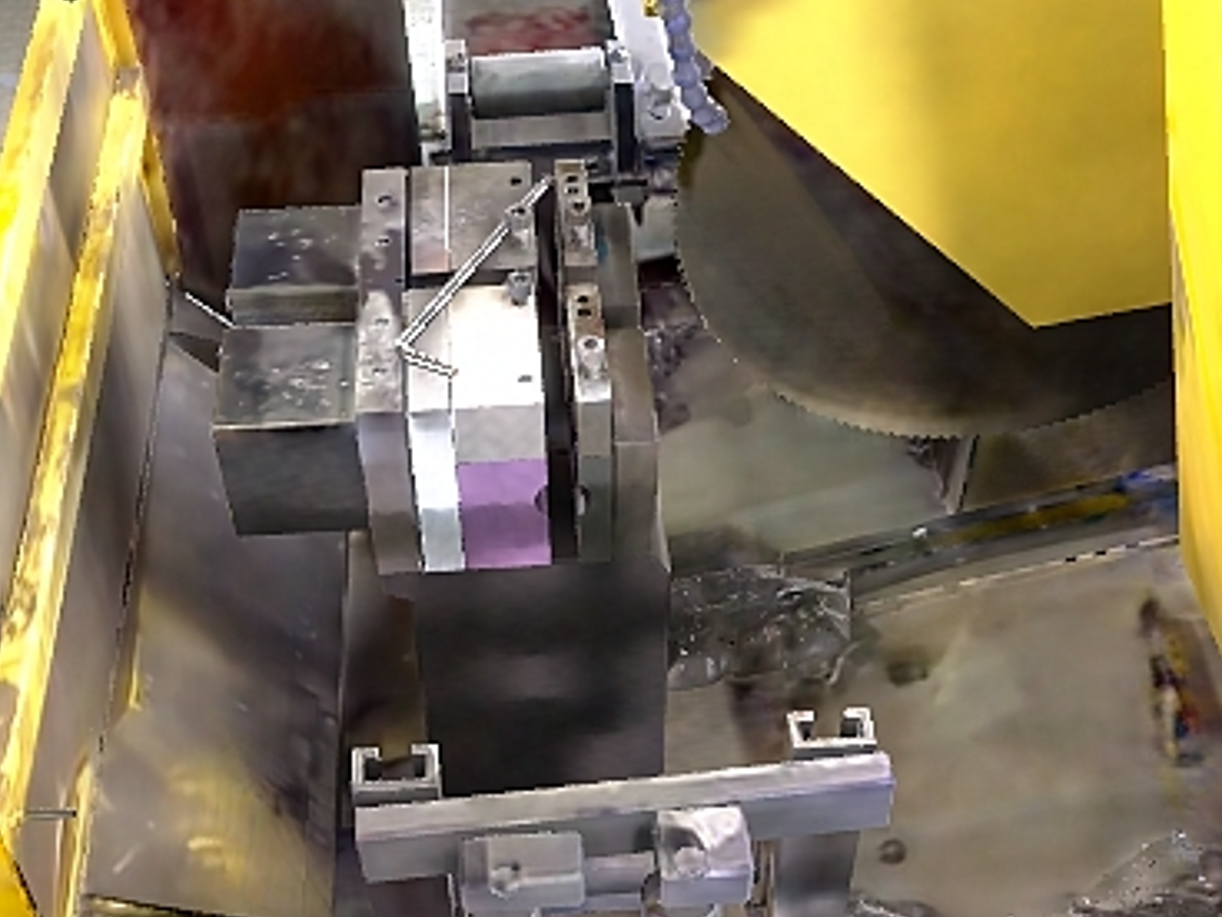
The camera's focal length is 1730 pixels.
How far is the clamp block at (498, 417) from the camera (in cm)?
108.4
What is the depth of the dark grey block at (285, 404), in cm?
107.3
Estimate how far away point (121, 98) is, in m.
1.372
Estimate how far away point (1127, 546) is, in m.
1.284
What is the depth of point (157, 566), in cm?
133.2
